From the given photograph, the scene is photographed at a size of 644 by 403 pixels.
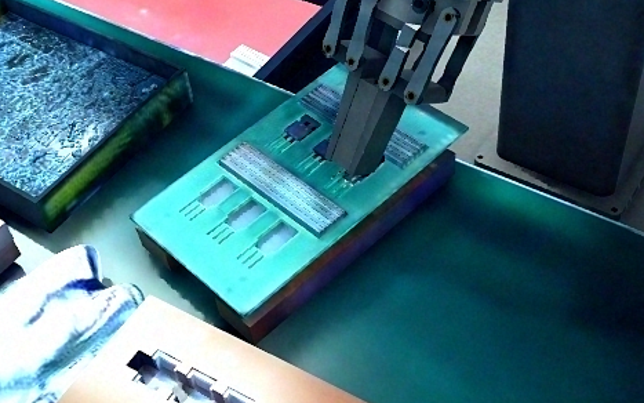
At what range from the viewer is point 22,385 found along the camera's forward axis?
19.01 inches

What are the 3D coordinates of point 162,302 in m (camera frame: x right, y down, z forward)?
(-0.089, 0.056, 0.490)

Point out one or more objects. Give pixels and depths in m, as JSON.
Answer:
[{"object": "black tray", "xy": [178, 94], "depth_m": 0.659}, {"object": "green board", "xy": [185, 231], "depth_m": 0.549}]

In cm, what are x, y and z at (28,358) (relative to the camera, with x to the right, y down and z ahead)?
(-16.3, 8.7, 48.8)

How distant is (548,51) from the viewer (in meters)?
0.877

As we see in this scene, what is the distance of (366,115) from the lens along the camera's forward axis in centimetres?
52.5

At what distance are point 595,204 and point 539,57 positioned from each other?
0.605 feet

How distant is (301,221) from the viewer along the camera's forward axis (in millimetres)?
545

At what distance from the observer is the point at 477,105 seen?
1.102 m

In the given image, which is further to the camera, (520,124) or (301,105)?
(520,124)

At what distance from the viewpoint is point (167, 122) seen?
26.04 inches

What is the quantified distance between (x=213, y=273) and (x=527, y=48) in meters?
0.495

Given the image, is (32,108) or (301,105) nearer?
(301,105)

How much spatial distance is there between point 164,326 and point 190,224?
0.090 m

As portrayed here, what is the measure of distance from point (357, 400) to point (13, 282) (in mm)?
241

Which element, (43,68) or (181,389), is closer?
(181,389)

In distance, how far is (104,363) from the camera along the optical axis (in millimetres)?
467

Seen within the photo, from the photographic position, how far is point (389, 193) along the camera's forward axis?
555mm
